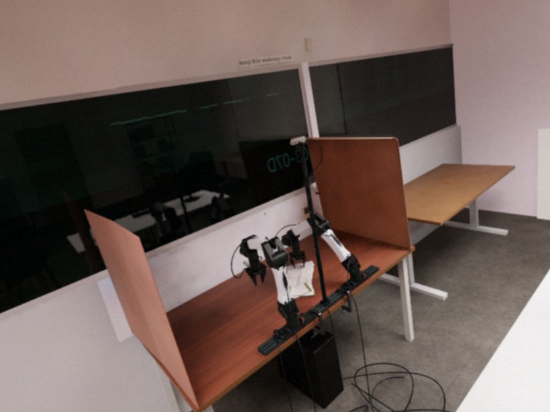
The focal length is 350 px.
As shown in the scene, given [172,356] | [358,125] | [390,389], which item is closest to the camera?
[172,356]

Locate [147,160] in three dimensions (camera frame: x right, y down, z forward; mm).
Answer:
(-732, -266, 2040)

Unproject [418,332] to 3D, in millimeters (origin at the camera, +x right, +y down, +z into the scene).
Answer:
(1073, 939, 2636)

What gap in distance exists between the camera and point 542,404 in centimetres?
112.0

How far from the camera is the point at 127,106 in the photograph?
1.932 metres

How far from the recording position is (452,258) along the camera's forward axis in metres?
3.496

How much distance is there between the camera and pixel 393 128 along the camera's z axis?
348.0 cm

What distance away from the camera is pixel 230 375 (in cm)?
158.9

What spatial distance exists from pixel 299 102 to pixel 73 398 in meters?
2.329

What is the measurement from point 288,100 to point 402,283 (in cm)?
155.6

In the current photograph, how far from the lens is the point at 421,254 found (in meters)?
3.686

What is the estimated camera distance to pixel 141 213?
6.756 feet

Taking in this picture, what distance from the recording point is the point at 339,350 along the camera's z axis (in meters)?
2.628

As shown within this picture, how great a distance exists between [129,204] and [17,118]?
657mm

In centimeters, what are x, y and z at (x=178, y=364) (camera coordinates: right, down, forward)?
(-38.2, 63.1, 144.2)

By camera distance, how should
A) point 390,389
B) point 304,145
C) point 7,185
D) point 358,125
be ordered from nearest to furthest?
point 7,185
point 390,389
point 304,145
point 358,125

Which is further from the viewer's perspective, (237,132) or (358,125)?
(358,125)

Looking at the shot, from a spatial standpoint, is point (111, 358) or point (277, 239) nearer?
point (277, 239)

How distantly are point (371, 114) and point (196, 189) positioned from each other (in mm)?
1866

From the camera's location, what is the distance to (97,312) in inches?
76.41

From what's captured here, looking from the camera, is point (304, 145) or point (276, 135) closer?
point (276, 135)

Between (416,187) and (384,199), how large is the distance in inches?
53.14

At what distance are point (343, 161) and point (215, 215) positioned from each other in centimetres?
97.1
